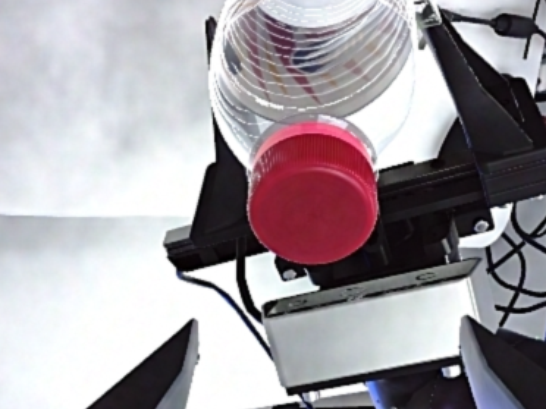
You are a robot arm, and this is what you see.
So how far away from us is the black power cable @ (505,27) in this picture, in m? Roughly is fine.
0.55 metres

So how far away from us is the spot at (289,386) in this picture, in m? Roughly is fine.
0.24 metres

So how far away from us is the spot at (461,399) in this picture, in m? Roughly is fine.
0.31 metres

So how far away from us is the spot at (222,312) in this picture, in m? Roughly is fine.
0.53 metres

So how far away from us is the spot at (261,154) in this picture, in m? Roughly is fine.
0.19 metres

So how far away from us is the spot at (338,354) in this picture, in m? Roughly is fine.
0.24 metres

